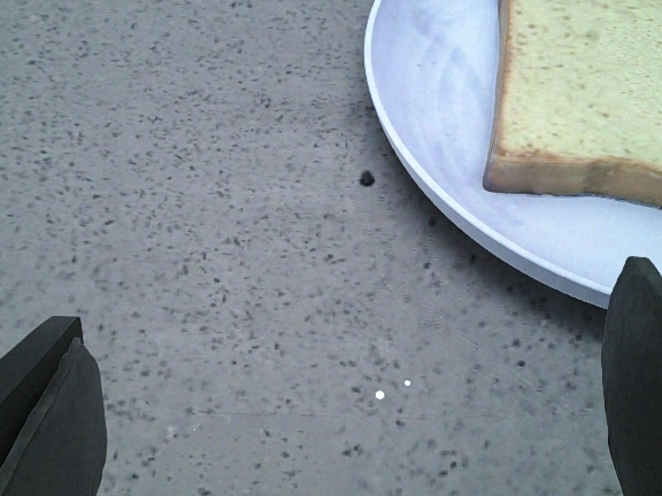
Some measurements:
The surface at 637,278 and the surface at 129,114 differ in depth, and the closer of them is the surface at 637,278.
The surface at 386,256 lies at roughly 0.312 metres from the camera.
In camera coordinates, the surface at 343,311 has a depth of 0.296 metres.
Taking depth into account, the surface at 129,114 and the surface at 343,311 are 0.118 metres apart.
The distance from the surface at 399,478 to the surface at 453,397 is 0.032 metres.
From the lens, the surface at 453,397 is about 0.279 metres away.
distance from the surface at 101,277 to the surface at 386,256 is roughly 0.095 metres
